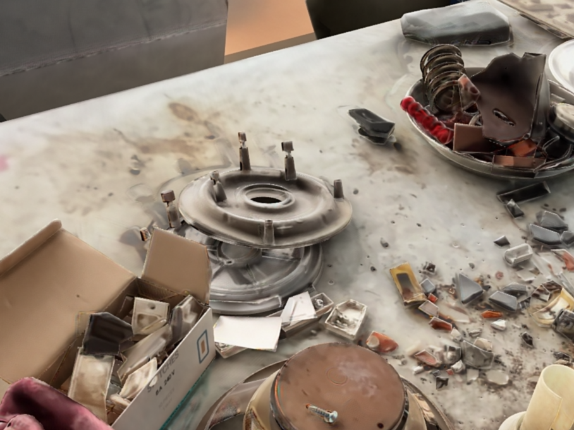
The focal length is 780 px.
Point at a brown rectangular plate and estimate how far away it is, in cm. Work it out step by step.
Location: (463, 142)
Opposite edges: (479, 152), (481, 126)
Size in the image = √((481 − 479)² + (152 − 126)²) = 26 px
Real size ≈ 2.9 cm
Depth = focal length × real size / size in the image = 780 × 2.9 / 26 = 87.0 cm
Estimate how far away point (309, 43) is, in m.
1.092
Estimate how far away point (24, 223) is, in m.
0.743
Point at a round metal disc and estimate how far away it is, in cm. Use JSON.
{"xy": [320, 212], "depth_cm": 73.8}
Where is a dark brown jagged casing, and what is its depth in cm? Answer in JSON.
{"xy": [520, 80], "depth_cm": 87.9}
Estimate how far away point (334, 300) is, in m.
0.693
